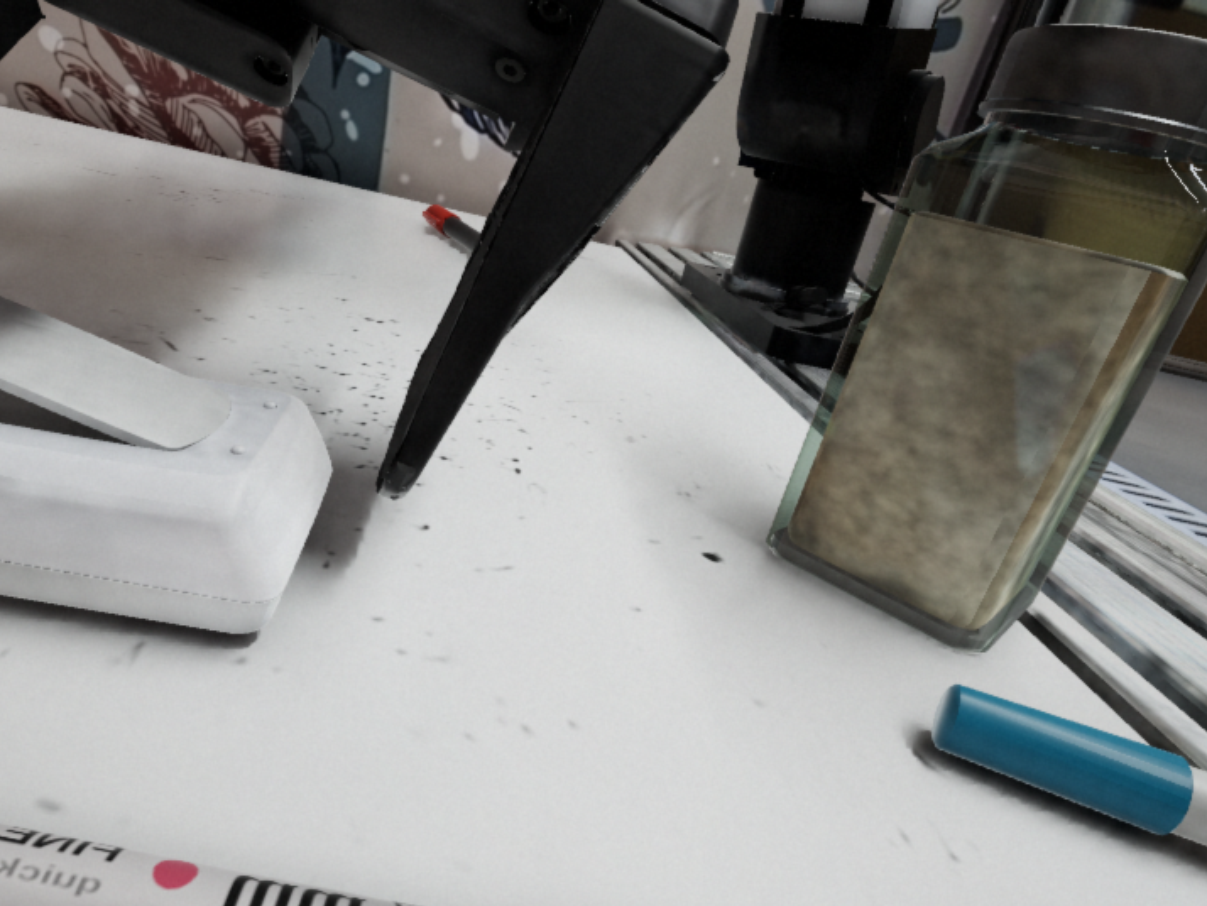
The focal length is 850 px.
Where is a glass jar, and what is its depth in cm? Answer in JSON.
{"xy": [891, 482], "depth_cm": 16.7}
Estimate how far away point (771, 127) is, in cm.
42.2
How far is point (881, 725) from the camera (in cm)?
13.5
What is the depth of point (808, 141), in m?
0.415
